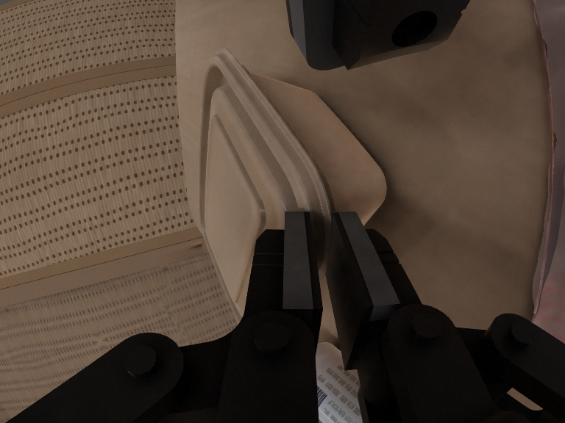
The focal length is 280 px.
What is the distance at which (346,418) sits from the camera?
0.471 ft

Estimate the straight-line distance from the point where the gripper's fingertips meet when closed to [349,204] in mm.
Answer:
29

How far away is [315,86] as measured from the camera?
154mm

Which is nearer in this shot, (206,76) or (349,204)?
(349,204)

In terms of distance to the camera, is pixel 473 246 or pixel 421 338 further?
pixel 473 246

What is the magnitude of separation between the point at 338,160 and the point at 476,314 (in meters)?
0.098

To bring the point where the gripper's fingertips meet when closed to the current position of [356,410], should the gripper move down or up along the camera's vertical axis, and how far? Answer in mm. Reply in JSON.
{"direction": "down", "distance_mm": 119}

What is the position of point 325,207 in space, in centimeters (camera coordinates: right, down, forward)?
(1.2, -0.1, 7.5)

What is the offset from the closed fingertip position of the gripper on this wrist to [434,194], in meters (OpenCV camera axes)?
(0.058, -0.019, 0.036)

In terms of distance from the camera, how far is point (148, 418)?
0.084 feet

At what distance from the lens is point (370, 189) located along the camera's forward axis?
10.8 centimetres

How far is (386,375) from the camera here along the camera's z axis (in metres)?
0.037

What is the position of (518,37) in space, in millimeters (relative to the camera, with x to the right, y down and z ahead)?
(82, -61, 58)

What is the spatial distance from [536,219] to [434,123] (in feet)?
0.189

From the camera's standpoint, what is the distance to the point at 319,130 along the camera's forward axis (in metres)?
0.113

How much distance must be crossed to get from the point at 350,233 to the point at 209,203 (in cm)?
13.2

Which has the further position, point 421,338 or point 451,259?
point 451,259

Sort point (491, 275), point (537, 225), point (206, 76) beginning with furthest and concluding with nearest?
1. point (206, 76)
2. point (491, 275)
3. point (537, 225)

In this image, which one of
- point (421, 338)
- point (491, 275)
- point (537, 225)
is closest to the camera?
point (421, 338)

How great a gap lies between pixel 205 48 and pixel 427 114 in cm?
26.7

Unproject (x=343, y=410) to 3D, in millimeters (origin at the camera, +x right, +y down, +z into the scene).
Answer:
(41, 133, 148)

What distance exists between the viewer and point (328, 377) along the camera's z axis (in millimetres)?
171

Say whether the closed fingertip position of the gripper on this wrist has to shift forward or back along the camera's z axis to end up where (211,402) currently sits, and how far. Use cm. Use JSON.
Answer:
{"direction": "back", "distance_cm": 4.3}

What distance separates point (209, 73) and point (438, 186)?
12.5 centimetres

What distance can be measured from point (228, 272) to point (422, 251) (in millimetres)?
120

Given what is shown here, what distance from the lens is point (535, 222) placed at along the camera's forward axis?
73 millimetres

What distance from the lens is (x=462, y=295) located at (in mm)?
108
